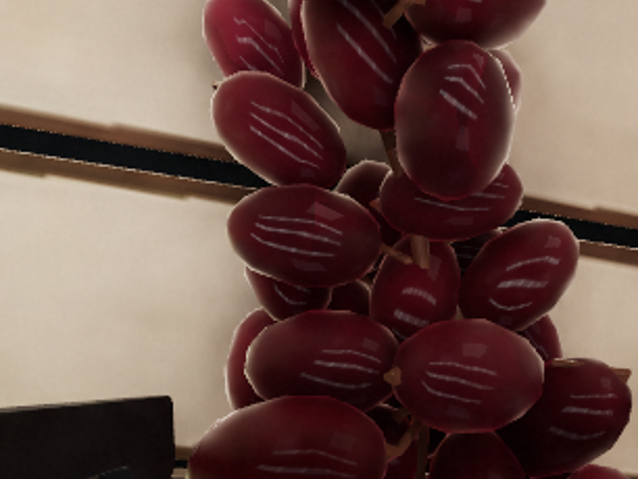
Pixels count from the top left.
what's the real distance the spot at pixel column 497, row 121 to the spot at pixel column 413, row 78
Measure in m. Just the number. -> 0.012
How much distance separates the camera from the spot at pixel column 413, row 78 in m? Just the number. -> 0.063
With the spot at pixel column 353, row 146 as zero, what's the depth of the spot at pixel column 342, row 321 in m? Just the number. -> -0.041
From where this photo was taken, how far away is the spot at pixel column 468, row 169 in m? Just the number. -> 0.066
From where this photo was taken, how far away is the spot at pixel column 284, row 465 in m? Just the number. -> 0.063
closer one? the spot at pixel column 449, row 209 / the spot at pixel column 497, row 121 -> spot at pixel column 497, row 121
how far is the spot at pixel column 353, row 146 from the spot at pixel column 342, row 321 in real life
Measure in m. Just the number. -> 0.054
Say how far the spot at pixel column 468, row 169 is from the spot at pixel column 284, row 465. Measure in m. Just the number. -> 0.045
